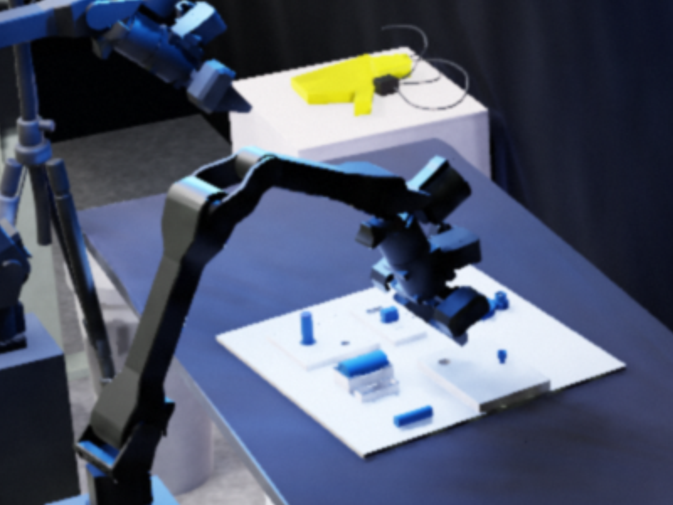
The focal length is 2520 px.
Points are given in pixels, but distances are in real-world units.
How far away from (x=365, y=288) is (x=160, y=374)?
2.014ft

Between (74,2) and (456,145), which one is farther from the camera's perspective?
(456,145)

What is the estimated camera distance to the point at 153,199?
3.732 metres

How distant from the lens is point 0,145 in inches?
191.02

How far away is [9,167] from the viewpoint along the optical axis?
3564 mm

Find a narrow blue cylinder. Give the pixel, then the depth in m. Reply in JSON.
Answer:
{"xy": [419, 411], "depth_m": 3.054}

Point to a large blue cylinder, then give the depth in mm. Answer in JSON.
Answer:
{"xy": [374, 362], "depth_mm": 3147}

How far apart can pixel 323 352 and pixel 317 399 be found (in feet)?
0.360

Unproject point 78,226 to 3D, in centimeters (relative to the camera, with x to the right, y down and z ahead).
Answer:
(-36.8, -3.7, 359.2)

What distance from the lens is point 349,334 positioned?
10.706 feet

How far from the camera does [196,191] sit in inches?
111.22

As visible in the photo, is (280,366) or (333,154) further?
(333,154)

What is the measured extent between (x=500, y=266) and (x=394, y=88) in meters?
1.106

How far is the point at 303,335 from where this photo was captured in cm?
323.9

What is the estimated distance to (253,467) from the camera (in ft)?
9.895

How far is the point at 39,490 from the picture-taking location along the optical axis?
336.2 centimetres

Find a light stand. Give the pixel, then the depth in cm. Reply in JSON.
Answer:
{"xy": [54, 194], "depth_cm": 357.9}

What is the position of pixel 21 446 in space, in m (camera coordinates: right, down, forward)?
(-0.416, 0.256, 3.325)

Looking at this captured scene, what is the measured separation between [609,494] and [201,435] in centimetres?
183.8
